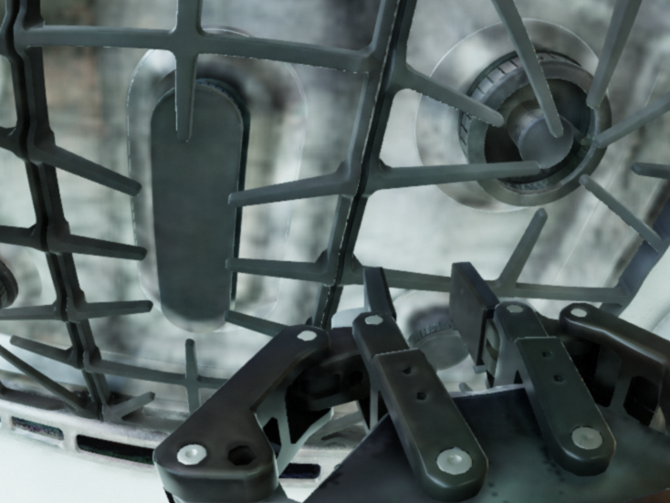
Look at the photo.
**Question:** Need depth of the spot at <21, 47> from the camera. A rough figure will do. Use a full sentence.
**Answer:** The picture puts the spot at <21, 47> at a depth of 8 in.

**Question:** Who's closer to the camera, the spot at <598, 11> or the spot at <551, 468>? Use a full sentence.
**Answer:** Checking the spot at <598, 11> against the spot at <551, 468>, the one with less depth is the spot at <551, 468>.

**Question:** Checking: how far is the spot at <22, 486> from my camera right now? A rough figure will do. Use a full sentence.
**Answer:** The distance from the camera to the spot at <22, 486> is 17 in.

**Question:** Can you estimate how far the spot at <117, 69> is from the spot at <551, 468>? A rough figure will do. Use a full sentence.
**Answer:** The segment joining the spot at <551, 468> and the spot at <117, 69> has a length of 13 in.

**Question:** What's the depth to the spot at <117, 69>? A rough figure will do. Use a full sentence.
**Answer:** By my estimate, the spot at <117, 69> is 12 in from the camera.

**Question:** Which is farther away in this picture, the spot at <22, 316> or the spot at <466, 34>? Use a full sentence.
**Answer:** As for the spot at <22, 316> and the spot at <466, 34>, the farther away is the spot at <22, 316>.

